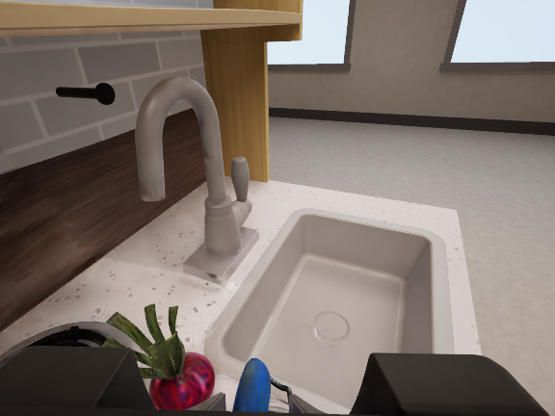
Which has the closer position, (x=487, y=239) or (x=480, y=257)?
(x=480, y=257)

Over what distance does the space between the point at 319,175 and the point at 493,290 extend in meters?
1.106

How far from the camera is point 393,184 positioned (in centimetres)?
187.9

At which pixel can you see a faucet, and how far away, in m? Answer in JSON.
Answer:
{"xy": [215, 172], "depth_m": 0.288}

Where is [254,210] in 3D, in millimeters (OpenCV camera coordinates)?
(-36, 3, 439)

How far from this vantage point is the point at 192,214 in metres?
0.429

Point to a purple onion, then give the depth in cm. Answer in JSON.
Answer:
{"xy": [177, 383], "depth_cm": 20.1}

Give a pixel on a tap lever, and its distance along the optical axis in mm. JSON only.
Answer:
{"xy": [238, 171], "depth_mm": 339}

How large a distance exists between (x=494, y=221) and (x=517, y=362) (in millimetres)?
810

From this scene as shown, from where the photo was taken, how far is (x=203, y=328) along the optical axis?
262mm

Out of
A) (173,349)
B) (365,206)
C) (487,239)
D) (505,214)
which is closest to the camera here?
(173,349)

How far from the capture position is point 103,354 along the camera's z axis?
0.148ft

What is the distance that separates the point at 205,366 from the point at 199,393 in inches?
0.74

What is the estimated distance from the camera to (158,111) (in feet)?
0.665

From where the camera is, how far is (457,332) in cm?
26.8

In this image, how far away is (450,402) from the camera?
4.2 centimetres

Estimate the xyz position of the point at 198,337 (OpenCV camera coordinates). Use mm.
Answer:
(-69, 111, 254)

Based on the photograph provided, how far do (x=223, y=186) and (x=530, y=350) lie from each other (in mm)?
1097

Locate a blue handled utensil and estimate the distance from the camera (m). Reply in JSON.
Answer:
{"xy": [259, 385], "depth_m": 0.160}

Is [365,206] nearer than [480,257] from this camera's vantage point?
Yes

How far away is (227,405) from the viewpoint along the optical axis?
0.209 metres
